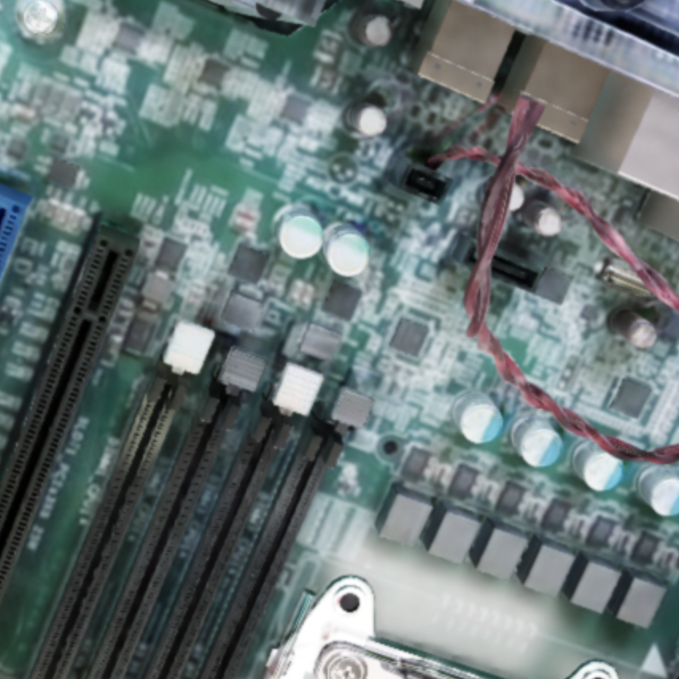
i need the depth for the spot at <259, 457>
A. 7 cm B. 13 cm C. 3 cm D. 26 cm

D. 26 cm

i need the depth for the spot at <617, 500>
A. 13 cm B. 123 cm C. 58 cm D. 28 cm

D. 28 cm

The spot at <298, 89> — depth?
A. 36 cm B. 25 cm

B. 25 cm

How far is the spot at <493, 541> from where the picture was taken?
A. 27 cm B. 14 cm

A. 27 cm

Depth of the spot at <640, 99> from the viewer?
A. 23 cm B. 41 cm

A. 23 cm

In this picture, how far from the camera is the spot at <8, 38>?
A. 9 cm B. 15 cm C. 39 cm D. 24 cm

D. 24 cm

